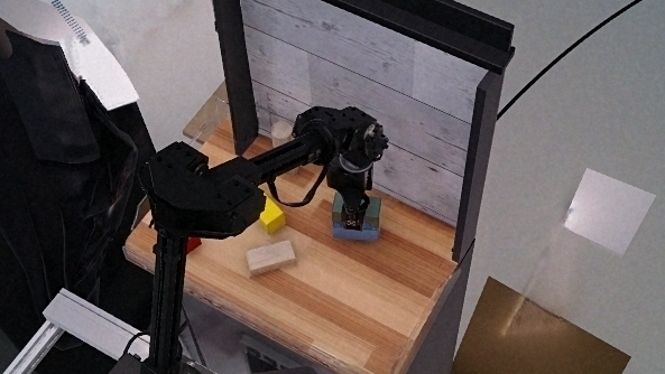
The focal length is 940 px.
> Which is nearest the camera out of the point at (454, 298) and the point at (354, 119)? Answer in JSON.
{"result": "point at (354, 119)"}
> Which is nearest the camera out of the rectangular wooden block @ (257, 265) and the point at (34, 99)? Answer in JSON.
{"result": "rectangular wooden block @ (257, 265)"}
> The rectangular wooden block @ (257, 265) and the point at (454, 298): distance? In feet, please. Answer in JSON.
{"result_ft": 0.9}
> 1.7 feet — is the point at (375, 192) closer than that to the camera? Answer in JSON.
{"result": false}
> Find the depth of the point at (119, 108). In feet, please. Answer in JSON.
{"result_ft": 4.7}
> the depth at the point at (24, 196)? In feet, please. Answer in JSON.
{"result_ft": 4.3}
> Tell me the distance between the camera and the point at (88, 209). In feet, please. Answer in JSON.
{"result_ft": 4.3}
